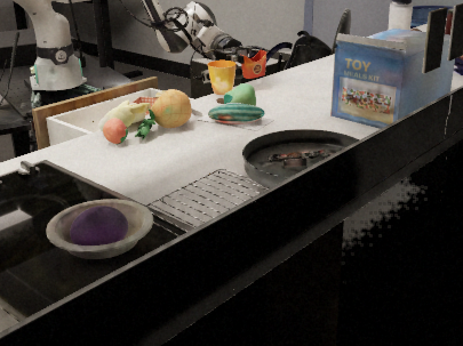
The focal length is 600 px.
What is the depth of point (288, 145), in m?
1.281
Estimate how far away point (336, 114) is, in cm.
146.5
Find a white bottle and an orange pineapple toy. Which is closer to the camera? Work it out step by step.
White bottle: at (400, 5), depth ≈ 203.1 cm
Orange pineapple toy: at (173, 115), depth ≈ 137.2 cm
Depths: 137.2 < 203.1
Answer: orange pineapple toy
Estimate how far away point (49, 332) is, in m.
0.618
